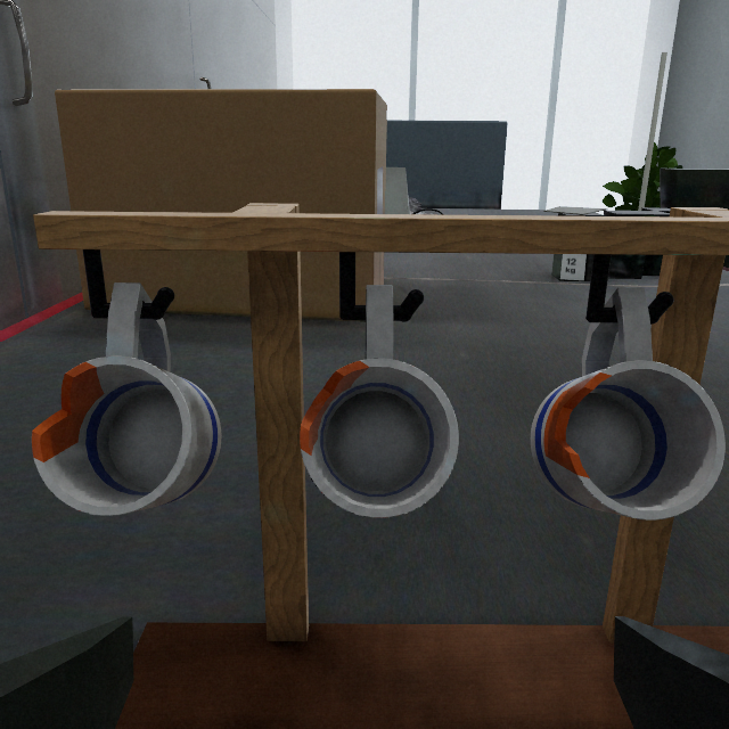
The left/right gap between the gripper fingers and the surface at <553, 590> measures 12 centimetres right.
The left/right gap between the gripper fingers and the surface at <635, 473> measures 11 centimetres right.
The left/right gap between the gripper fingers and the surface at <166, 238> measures 7 centimetres left.
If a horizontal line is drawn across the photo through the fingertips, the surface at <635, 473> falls above it.
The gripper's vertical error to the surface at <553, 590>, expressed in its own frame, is 12 centimetres down.
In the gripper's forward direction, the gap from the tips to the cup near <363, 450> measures 18 centimetres.
